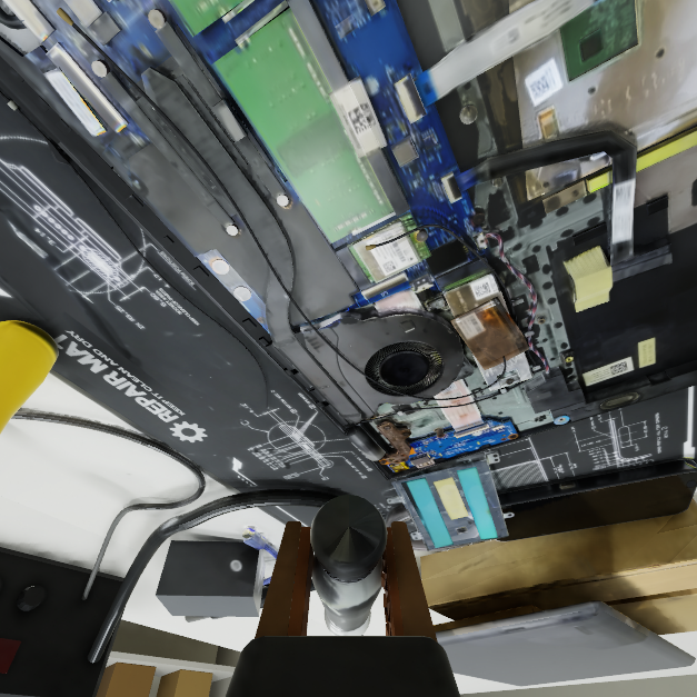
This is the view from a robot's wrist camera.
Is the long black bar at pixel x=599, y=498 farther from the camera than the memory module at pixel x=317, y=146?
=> Yes.
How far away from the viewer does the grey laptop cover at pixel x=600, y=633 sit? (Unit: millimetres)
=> ~360 mm.
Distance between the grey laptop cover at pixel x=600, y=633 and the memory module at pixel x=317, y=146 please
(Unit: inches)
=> ~17.4 in.
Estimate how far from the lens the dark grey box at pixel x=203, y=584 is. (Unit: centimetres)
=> ~39.8 cm.
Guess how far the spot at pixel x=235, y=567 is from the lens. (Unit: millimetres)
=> ~410 mm.
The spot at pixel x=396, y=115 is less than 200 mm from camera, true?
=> Yes.
